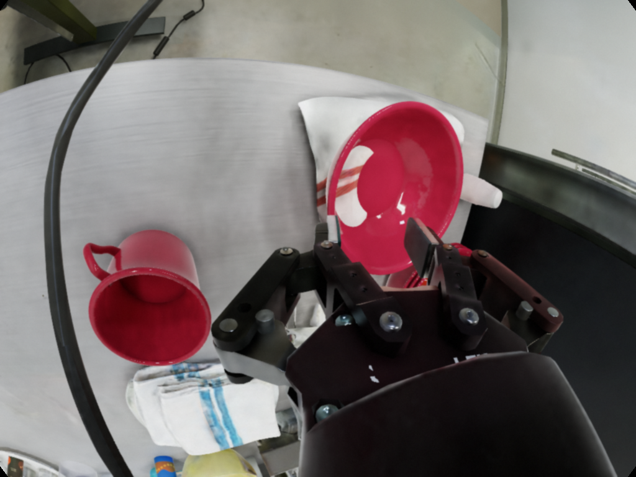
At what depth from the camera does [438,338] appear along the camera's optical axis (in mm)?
76

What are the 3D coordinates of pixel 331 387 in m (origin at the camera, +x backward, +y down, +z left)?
(-0.062, 0.038, -0.003)

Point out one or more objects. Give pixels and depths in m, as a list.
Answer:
- red mug (165,330): 0.202 m
- white towels (225,410): 0.277 m

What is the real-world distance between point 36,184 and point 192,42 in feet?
3.257

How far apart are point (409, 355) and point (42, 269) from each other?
0.300m

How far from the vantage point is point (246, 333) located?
0.077m

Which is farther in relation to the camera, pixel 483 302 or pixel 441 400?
pixel 483 302

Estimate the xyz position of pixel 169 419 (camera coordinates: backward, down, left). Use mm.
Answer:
(-234, 214, 175)

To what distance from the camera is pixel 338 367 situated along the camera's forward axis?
2.67 inches

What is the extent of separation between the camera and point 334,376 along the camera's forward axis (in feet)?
0.213

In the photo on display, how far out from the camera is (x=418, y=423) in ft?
0.109

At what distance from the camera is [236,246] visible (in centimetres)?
25.2

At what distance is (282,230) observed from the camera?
268mm

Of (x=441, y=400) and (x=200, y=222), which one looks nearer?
(x=441, y=400)

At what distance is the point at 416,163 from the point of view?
281mm

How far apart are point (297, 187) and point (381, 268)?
0.373 ft

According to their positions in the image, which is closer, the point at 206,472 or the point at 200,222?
the point at 200,222

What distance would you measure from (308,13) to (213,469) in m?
1.517
